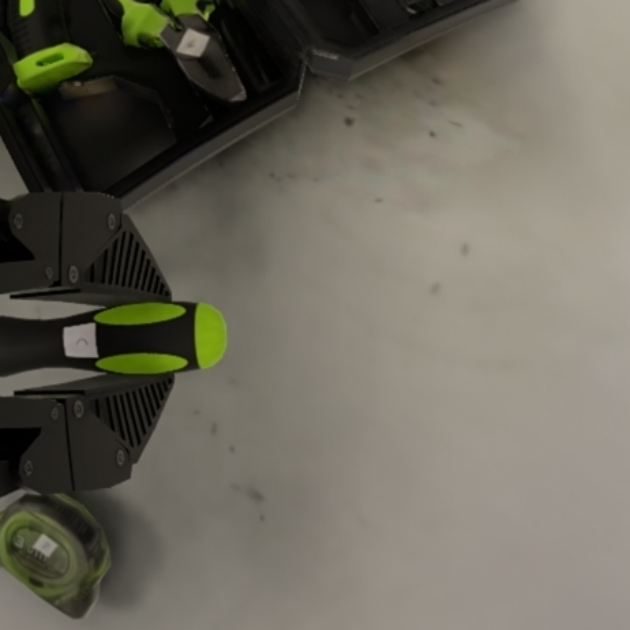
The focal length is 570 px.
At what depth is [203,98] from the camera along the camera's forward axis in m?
0.29

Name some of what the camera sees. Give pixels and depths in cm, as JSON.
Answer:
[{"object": "green tape measure", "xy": [59, 562], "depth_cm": 25.3}, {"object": "green handled pliers", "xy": [205, 64], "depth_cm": 27.0}]

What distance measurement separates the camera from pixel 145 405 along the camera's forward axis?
17.9 cm

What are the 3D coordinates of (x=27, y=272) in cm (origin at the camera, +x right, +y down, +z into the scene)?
(-6.4, -1.1, 11.7)

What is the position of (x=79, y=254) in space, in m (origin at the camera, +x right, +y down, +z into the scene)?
(-0.062, -0.017, 0.142)

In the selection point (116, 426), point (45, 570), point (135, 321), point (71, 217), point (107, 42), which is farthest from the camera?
point (107, 42)

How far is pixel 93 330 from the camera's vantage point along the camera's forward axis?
190mm

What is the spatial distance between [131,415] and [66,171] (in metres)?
0.17

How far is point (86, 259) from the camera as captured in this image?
5.72 inches

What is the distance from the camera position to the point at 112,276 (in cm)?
16.0

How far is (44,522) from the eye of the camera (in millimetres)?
253

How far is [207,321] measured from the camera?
0.635ft

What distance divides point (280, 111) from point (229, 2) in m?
0.08

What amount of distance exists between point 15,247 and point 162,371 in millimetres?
88

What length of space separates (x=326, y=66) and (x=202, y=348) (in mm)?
173

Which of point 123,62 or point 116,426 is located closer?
point 116,426

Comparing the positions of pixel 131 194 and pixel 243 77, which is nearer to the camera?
pixel 131 194

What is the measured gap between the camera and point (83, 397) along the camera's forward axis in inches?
5.53
